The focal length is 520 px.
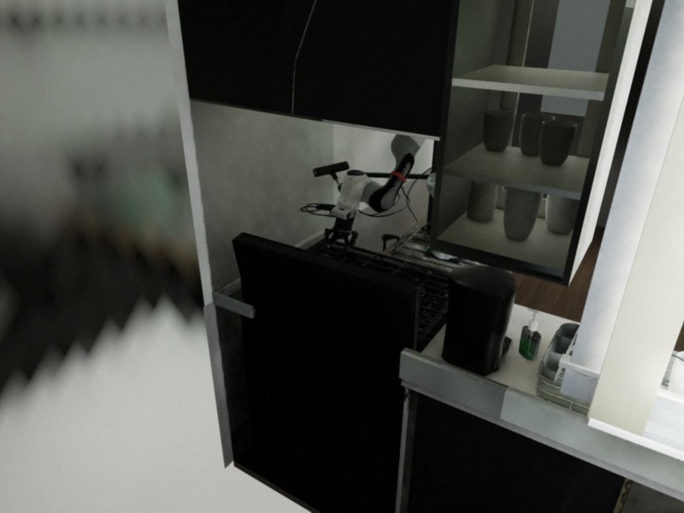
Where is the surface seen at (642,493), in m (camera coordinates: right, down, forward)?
(1.148, 0.907, 2.008)

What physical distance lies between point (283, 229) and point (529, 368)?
1.211 meters

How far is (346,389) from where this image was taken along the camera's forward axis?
1.991 metres

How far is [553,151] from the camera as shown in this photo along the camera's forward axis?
4.395 ft

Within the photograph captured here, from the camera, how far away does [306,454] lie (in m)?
2.290

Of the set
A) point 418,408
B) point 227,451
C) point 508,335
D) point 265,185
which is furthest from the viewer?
point 227,451

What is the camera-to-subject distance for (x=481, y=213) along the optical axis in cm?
152.6

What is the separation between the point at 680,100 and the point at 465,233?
60.1cm

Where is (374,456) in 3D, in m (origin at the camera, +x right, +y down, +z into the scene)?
(0.125, 0.783, 2.054)

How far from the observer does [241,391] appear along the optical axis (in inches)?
95.79

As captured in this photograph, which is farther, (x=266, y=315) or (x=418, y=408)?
(x=266, y=315)

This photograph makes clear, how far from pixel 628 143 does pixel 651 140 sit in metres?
0.042

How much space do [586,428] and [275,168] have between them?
1508 millimetres

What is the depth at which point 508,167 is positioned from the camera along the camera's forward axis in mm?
1354

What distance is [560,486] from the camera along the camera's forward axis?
61.39 inches

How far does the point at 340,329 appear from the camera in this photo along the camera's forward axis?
6.185 feet
